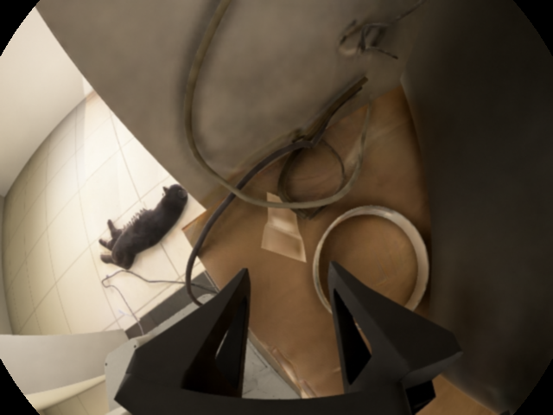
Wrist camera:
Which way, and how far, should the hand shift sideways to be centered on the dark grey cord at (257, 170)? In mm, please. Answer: Roughly 21 mm left for the dark grey cord at (257, 170).
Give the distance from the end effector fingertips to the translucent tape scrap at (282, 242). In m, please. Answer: 0.037 m in a straight line.
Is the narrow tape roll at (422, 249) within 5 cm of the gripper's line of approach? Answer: No.
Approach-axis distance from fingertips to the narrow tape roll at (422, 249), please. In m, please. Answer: Still 0.019 m.
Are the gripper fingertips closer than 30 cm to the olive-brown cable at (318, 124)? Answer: Yes.
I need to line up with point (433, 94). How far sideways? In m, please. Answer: Looks like 0.121 m right.
